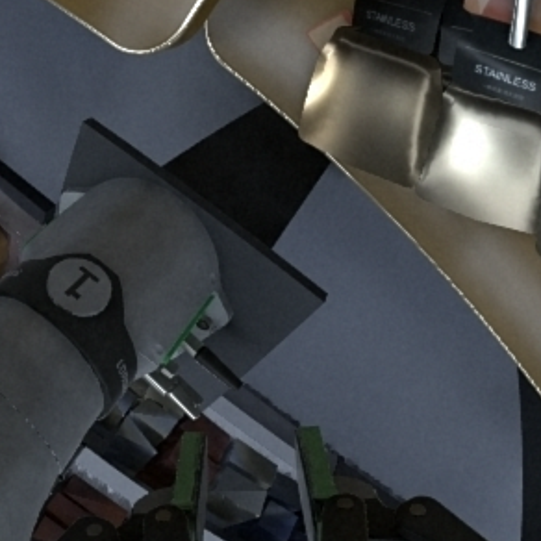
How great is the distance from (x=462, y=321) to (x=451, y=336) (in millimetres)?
54

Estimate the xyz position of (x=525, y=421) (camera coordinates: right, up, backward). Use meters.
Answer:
(0.527, -0.297, -0.765)

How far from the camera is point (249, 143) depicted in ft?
1.75

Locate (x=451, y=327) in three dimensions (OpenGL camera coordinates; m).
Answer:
(0.439, -0.130, -1.004)

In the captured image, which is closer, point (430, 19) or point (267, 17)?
point (430, 19)

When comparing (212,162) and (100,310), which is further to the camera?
(212,162)

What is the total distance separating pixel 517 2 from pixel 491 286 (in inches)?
9.11

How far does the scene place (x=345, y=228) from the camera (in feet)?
3.18

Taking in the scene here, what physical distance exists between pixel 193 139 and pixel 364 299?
0.55 metres

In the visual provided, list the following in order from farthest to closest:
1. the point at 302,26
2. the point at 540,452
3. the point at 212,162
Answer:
the point at 540,452
the point at 212,162
the point at 302,26

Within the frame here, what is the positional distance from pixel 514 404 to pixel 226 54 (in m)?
1.15

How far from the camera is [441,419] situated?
1.18 m

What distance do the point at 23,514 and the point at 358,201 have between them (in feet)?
2.79

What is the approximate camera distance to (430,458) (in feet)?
4.23

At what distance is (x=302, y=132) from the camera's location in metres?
0.32

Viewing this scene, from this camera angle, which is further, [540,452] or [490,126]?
[540,452]

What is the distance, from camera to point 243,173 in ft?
1.59

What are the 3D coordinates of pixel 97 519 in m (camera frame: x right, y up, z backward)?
(-0.046, -0.065, -0.097)

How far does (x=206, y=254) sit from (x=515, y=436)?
1206 millimetres

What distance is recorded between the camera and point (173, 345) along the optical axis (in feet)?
1.03

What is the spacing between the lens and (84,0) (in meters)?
0.26

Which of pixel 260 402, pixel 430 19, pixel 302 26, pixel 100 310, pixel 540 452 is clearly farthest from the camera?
pixel 260 402

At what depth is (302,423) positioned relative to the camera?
4.612 feet
